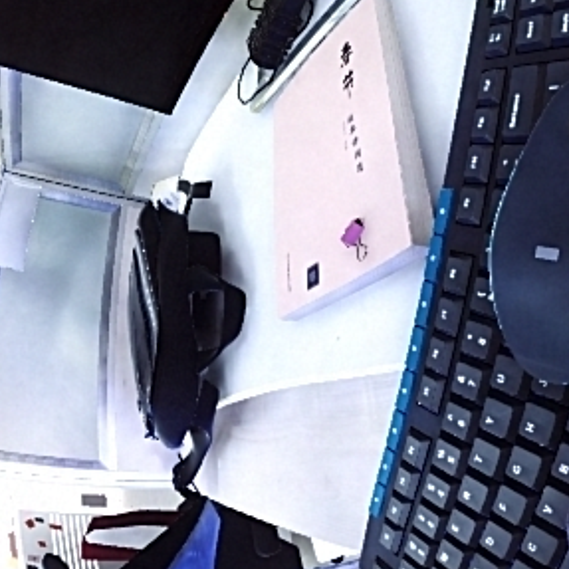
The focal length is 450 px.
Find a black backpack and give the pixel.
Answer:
(173,252)

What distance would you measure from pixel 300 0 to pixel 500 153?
0.338 metres

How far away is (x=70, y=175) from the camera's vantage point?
91.1 centimetres

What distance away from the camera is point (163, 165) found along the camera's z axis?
87.2 cm

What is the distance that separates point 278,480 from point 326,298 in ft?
0.971

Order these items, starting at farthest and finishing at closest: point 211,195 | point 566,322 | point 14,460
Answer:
point 14,460 > point 211,195 > point 566,322

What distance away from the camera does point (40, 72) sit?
483 millimetres

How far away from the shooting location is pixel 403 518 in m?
0.208

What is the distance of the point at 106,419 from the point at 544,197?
0.896m

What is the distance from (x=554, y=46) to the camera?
146 mm

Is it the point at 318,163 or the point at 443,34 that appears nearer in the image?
the point at 443,34

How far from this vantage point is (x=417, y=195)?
0.749 ft

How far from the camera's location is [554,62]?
143 mm

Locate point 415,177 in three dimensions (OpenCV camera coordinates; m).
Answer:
(0.070, -0.058, 0.232)

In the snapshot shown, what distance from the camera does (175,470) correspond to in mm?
707

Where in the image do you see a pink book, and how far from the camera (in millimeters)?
[369,177], 256 millimeters

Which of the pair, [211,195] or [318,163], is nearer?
[318,163]

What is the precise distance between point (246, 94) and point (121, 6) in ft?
0.695

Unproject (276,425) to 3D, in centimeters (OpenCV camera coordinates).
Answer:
(-1.4, 16.2, 50.8)
